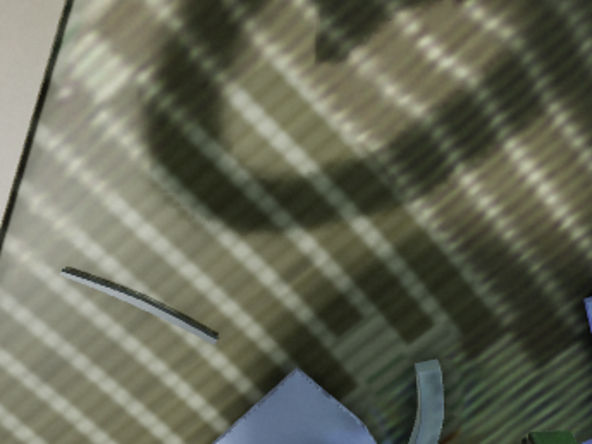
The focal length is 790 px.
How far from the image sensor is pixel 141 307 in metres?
0.294

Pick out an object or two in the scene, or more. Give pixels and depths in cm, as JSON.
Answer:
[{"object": "curved strip", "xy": [429, 377], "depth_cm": 30.3}]

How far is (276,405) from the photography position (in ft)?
1.020

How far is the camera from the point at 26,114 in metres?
0.262

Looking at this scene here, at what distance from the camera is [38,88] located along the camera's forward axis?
25.9 centimetres

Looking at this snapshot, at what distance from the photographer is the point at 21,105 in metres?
0.261

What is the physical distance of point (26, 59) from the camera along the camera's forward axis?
25.5 centimetres

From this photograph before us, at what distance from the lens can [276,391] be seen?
0.309 metres

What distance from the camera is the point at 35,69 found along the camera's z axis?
0.842 ft
